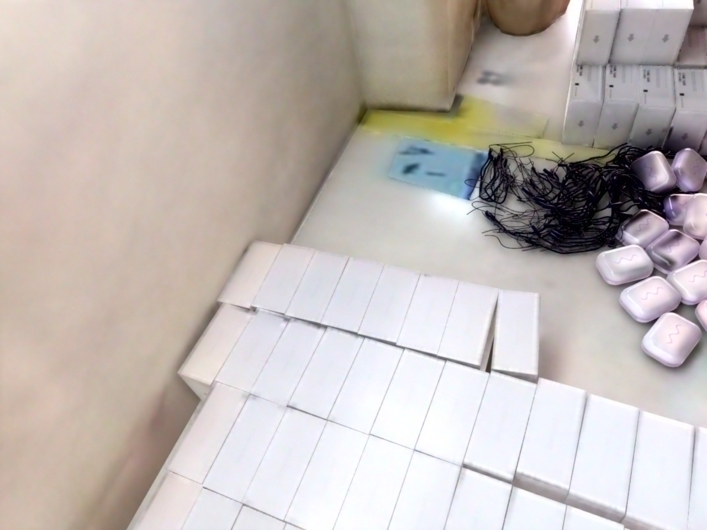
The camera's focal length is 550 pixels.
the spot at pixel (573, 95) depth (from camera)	32.1 in
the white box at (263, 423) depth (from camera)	22.5 in
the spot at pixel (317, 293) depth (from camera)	26.2 in
